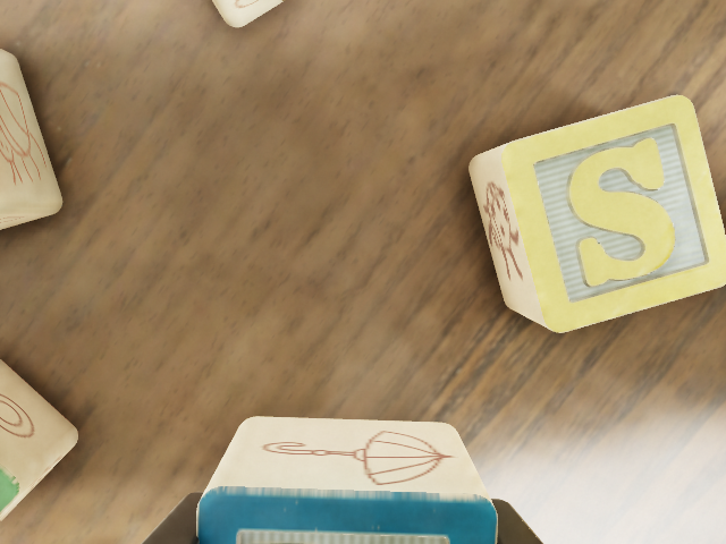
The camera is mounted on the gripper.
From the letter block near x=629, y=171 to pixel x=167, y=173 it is 80 mm.
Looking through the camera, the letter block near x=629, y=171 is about 122 mm away.
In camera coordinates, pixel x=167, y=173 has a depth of 149 mm.
